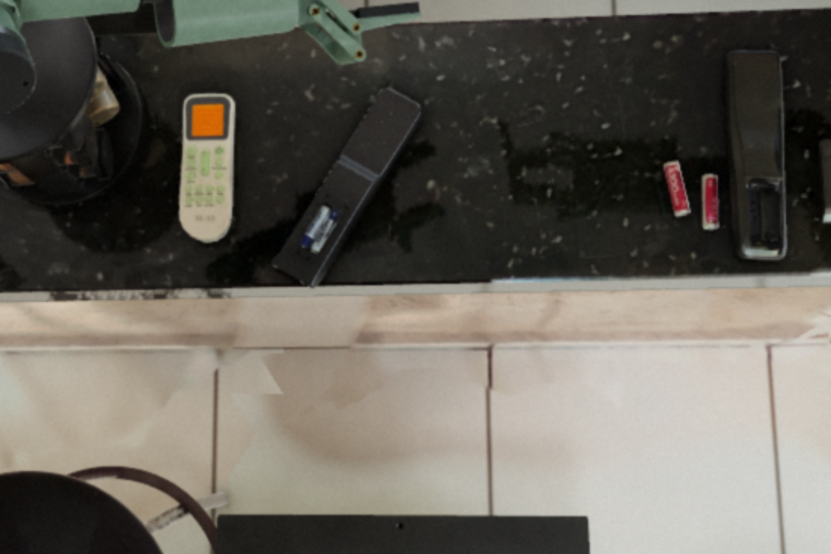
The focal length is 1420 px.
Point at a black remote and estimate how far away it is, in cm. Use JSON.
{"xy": [338, 192], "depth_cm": 134.7}
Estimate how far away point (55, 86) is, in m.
1.206
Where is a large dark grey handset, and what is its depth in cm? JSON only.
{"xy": [763, 139], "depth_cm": 131.2}
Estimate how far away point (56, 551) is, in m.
1.721
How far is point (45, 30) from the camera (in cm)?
122.0
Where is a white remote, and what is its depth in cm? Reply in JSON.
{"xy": [207, 123], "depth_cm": 137.1}
